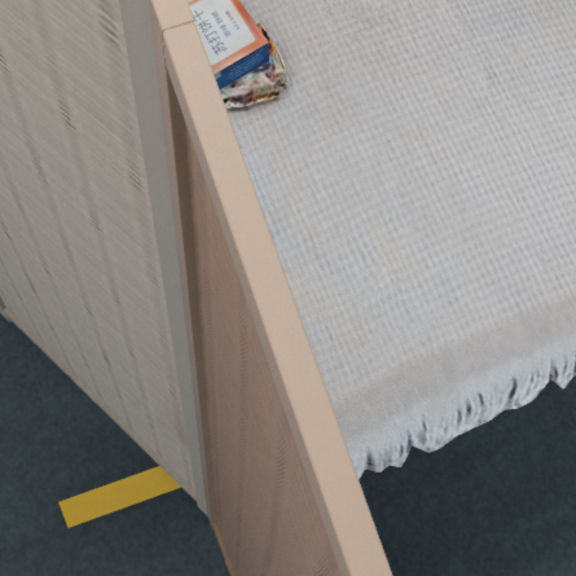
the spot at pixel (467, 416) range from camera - 1.50 m.
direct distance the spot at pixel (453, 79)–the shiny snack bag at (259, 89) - 0.24 m.
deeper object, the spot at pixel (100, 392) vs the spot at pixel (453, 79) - The spot at pixel (100, 392).
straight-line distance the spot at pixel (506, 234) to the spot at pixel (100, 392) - 0.79 m.
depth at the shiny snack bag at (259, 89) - 1.59 m.
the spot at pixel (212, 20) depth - 1.57 m.
